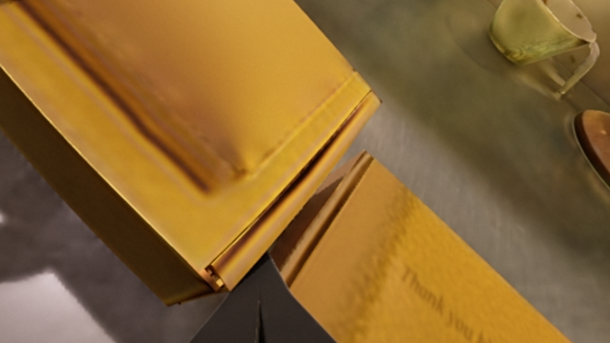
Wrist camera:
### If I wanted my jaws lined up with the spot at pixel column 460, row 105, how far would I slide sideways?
right by 0.232 metres

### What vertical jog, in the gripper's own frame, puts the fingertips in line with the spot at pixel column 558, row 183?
down by 0.100 metres

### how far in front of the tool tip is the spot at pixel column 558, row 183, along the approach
0.206 metres

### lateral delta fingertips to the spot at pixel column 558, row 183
right by 0.347 metres

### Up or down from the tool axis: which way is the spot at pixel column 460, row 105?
down

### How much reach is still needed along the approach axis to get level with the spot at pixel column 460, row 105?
0.246 metres

